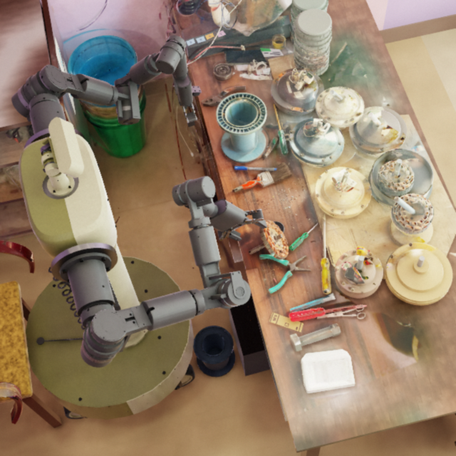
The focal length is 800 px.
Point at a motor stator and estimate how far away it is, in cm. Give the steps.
Location: (406, 217)
Endpoints: (390, 214), (433, 214)
Apparent size = 433 - 390 = 43 px
Physical size ≈ 12.9 cm
Depth = focal length · physical size / apparent size = 800 · 12.9 / 43 = 240.0 cm
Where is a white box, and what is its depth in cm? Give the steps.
Location: (323, 370)
Endpoints: (302, 374), (351, 366)
Apparent size = √((351 - 302)² + (374 - 366)²) = 50 px
Physical size ≈ 14.3 cm
Depth = focal length · physical size / apparent size = 800 · 14.3 / 50 = 228.8 cm
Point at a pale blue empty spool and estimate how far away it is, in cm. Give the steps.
Location: (240, 142)
Endpoints: (239, 92), (244, 163)
Apparent size = √((244 - 239)² + (163 - 92)²) = 71 px
Physical size ≈ 23.3 cm
Depth = focal length · physical size / apparent size = 800 · 23.3 / 71 = 262.5 cm
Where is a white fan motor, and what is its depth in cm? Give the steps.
Location: (337, 102)
Endpoints: (318, 96), (360, 117)
Apparent size = √((360 - 318)² + (117 - 96)²) = 47 px
Physical size ≈ 16.0 cm
Depth = focal length · physical size / apparent size = 800 · 16.0 / 47 = 272.3 cm
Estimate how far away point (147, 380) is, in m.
2.735
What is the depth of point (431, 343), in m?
2.329
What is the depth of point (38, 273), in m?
3.349
